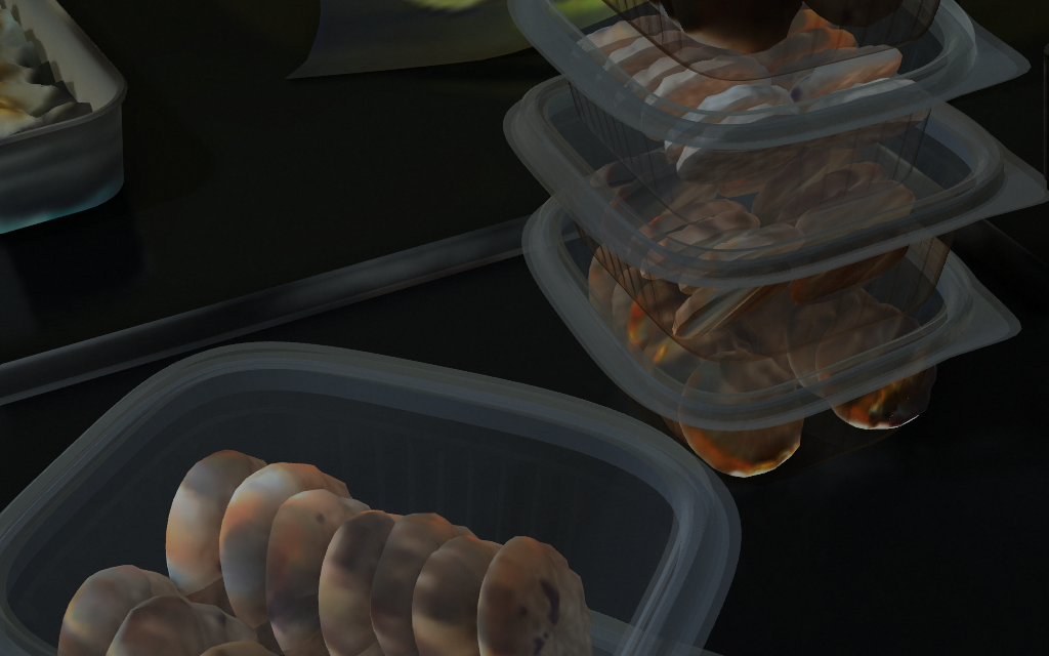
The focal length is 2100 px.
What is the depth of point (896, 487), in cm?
67.2
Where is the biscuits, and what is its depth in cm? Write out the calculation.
Position in the image: (910, 408)
Endpoints: (896, 427), (936, 377)
Span in pixels = sqrt((936 - 896)^2 + (427 - 377)^2) = 64 px
Actual span: about 2.2 cm
Depth = focal length * actual span / span in pixels = 2100 * 2.2 / 64 = 72.2 cm
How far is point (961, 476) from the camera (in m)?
0.676
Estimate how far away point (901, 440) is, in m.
0.693
